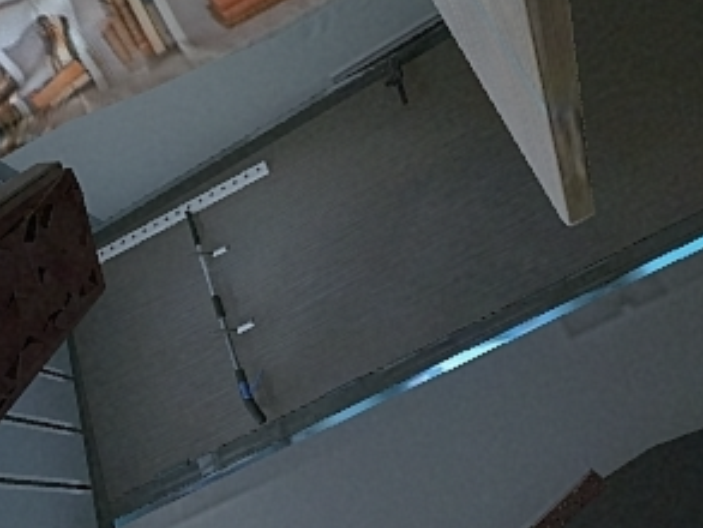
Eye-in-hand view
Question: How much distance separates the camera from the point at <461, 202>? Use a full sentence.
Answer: The depth of the point at <461, 202> is 2.01 metres.

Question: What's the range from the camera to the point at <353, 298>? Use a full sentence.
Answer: The camera depth at the point at <353, 298> is 2.04 metres.

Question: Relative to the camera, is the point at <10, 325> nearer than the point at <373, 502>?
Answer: Yes.

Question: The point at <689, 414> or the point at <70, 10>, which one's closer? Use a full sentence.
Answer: Between the point at <70, 10> and the point at <689, 414>, the one more in the foreground is the point at <70, 10>.

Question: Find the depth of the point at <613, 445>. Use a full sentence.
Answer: The camera's distance to the point at <613, 445> comes out to 1.52 metres.

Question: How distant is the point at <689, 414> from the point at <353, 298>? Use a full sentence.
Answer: The point at <353, 298> and the point at <689, 414> sit about 0.96 metres from each other.

